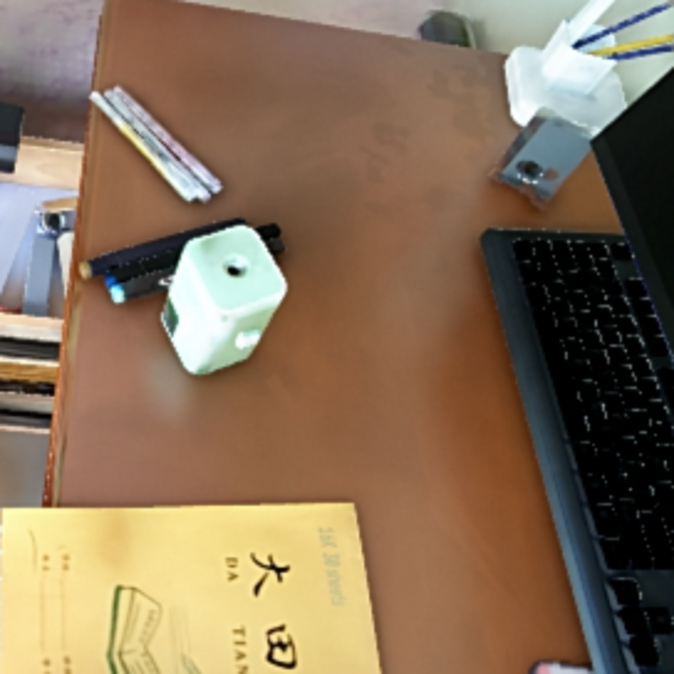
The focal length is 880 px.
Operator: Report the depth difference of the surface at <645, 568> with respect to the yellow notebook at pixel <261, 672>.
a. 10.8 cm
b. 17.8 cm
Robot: a
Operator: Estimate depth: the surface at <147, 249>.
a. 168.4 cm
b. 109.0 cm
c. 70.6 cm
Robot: c
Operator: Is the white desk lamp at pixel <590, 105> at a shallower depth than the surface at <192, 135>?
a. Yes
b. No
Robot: b
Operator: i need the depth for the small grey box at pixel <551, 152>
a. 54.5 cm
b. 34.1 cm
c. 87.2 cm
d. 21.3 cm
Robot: c
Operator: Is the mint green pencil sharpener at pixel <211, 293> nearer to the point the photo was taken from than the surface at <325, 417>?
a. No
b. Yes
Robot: b
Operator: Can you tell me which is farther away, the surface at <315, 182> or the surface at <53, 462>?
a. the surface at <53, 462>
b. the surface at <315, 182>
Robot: b
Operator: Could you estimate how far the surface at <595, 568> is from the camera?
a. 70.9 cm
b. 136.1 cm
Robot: a
